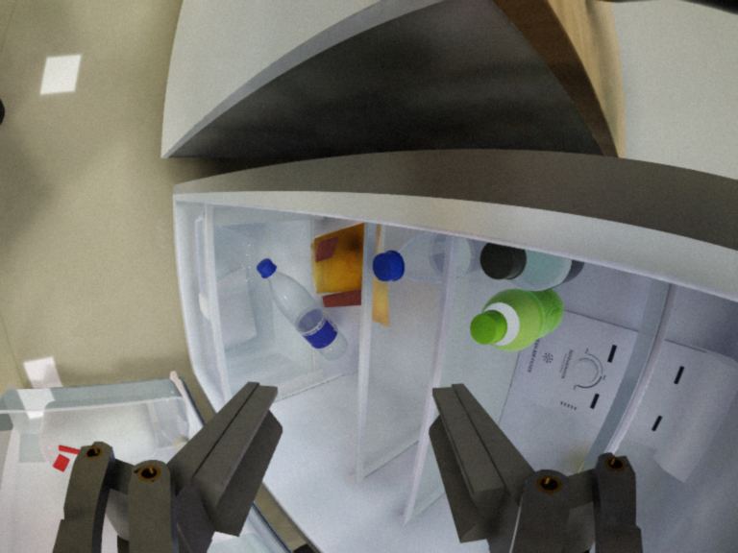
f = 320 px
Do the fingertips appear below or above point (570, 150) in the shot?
below
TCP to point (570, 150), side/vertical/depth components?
right: 29.2 centimetres, then up: 19.8 centimetres, then forward: 27.9 centimetres
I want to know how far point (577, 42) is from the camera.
roughly 11.1 centimetres
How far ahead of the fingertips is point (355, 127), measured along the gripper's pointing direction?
roughly 31.5 centimetres
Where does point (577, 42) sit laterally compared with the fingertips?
right: 11.4 centimetres
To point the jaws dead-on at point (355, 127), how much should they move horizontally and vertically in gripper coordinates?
left: 1.3 centimetres, then up: 21.7 centimetres
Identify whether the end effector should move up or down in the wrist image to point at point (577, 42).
up
